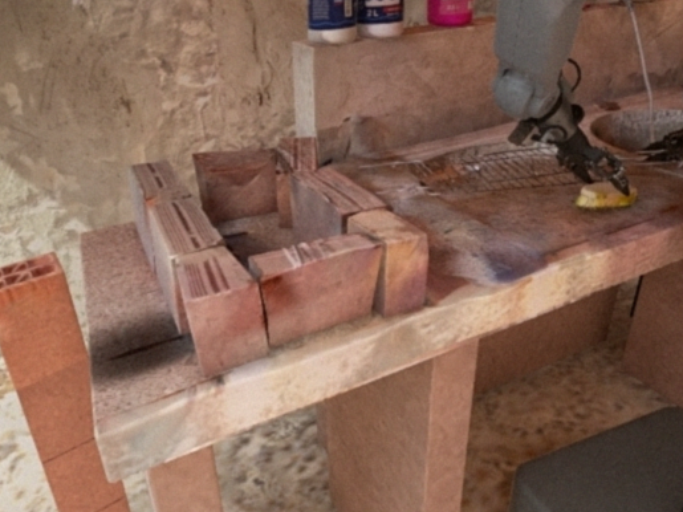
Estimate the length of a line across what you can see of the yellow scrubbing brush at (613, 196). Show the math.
True size ≈ 10.3 cm
Edges: (579, 196), (636, 196)
Size in the image = 636 − 579 = 57 px
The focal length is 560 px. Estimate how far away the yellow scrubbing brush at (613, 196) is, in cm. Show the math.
Distance = focal length × true size ÷ size in the image = 560 × 10.3 ÷ 57 = 101.2 cm
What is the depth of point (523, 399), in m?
1.859
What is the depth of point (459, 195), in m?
1.201
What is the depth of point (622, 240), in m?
0.927
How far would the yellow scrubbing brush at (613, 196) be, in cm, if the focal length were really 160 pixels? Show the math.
Distance = focal length × true size ÷ size in the image = 160 × 10.3 ÷ 57 = 28.9 cm
